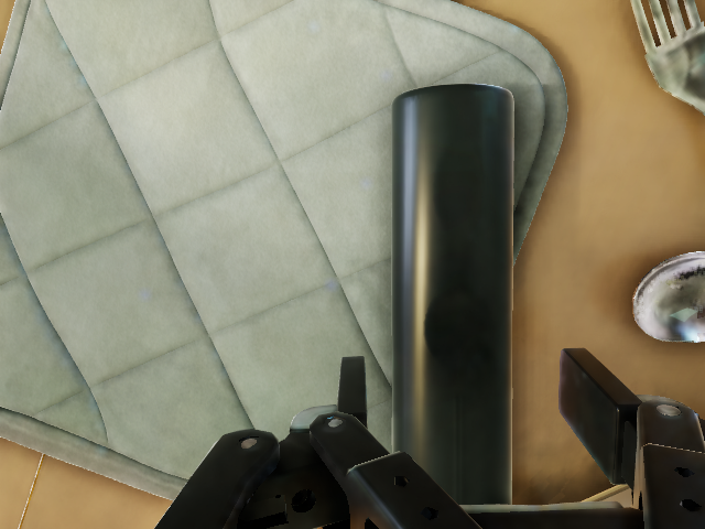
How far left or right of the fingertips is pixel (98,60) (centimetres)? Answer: From here, 13.1 centimetres left.
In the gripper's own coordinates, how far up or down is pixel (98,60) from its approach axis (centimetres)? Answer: The gripper's vertical error to pixel (98,60), expressed in its own frame, is 10.5 centimetres up.
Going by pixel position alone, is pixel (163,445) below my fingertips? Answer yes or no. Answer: Yes.
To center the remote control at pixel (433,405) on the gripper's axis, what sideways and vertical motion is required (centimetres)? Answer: The gripper should go 0.7 centimetres left and 1.4 centimetres down.
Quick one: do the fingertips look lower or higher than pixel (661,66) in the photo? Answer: In the photo, the fingertips appear lower than pixel (661,66).
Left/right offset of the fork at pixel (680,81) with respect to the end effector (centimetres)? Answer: Looks like 8.6 centimetres right.
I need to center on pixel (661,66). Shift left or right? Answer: right
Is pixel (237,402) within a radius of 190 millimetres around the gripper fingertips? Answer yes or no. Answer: yes
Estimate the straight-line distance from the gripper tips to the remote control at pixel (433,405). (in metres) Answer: approx 0.017 metres
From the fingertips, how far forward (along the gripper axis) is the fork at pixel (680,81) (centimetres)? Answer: 4.9 centimetres from the fingertips.
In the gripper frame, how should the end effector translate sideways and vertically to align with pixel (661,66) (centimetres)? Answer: The alignment correction needed for pixel (661,66) in gripper coordinates is 7.8 centimetres right and 10.2 centimetres up.
